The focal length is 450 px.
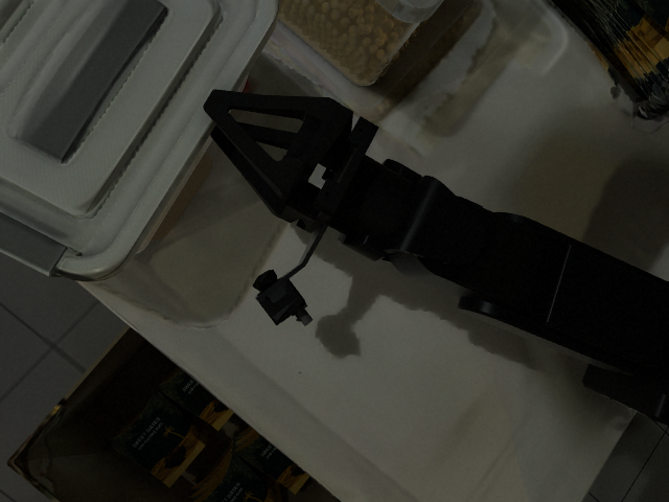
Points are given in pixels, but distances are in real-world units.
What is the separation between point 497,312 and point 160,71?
0.282 metres

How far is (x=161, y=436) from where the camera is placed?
3.032ft

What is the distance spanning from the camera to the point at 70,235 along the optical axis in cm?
28.5

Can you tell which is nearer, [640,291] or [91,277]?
[91,277]

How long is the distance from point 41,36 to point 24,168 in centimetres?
9.0

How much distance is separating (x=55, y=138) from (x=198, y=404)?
2.572ft

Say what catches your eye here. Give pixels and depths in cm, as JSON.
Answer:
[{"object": "dark green packaging", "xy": [166, 437], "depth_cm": 92.6}]

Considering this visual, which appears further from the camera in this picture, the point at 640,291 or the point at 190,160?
the point at 640,291

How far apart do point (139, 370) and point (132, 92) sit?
948 mm

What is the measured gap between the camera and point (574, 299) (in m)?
0.318

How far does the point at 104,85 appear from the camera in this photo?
283 mm

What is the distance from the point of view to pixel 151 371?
1090 mm

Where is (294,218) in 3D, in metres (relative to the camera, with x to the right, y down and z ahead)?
(-0.031, -0.025, 0.341)

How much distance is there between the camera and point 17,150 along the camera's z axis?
276mm

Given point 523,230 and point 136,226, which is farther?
point 523,230

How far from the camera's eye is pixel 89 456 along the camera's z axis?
0.864 m

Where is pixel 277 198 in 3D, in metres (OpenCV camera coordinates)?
(-0.043, -0.040, 0.338)

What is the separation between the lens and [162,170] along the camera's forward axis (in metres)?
0.291
